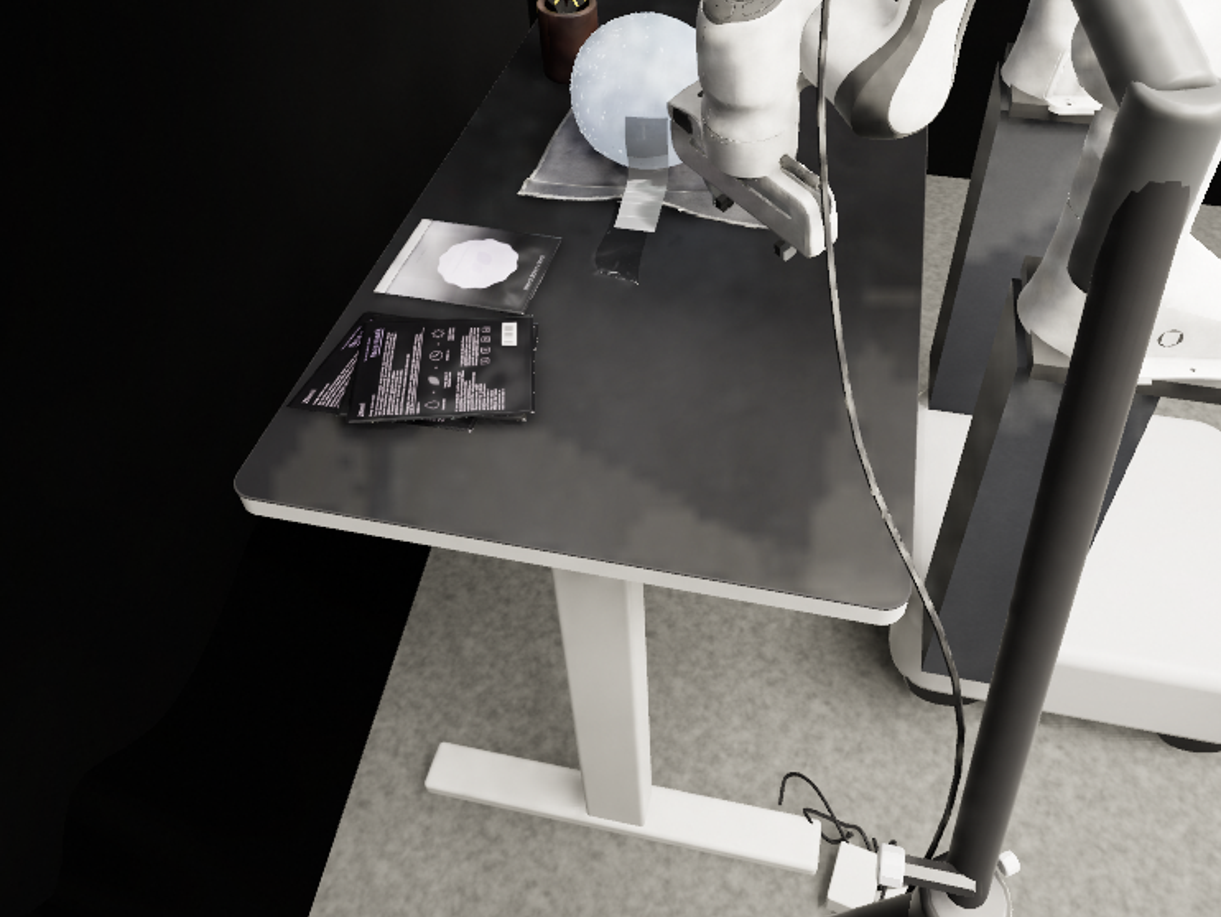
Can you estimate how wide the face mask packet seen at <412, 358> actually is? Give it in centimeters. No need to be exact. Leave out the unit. 18
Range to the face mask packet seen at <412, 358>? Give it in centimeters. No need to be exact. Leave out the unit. 100
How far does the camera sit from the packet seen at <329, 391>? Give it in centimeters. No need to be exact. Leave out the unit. 99
